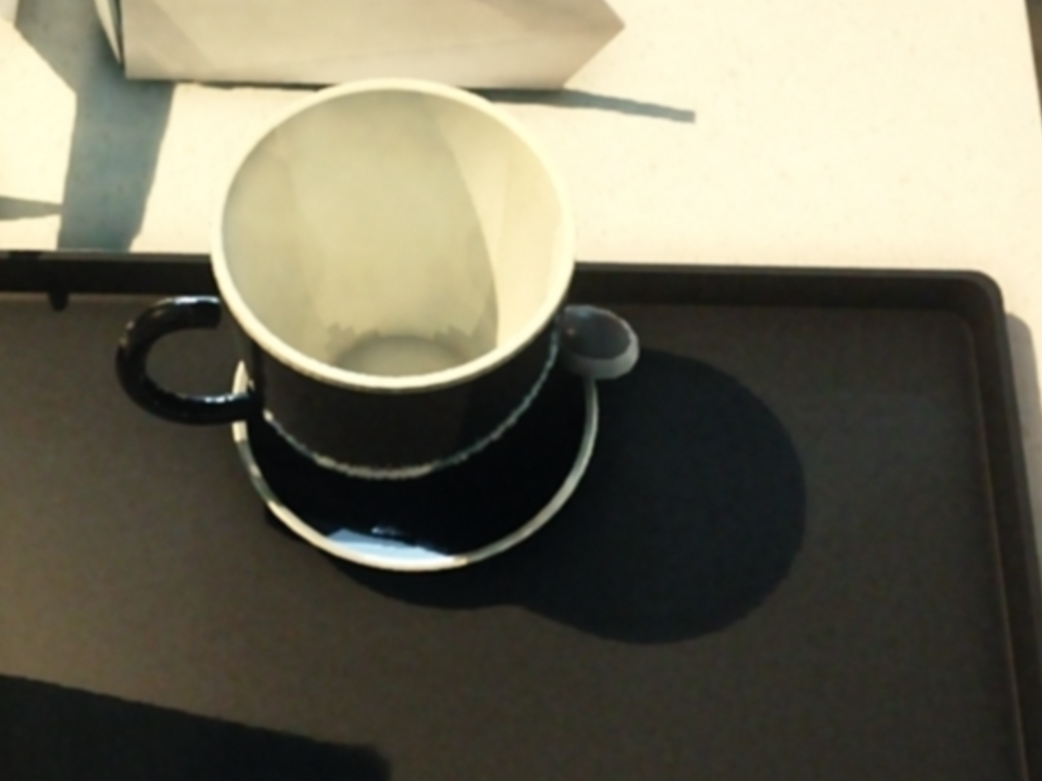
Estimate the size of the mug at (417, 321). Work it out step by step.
True size ≈ 10.6 cm
Endpoints: (347, 82), (467, 487)
Apparent size = √((467 − 347)² + (487 − 82)²) = 422 px
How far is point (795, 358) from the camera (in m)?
0.590
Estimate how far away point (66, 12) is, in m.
0.624
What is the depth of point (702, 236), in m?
0.612
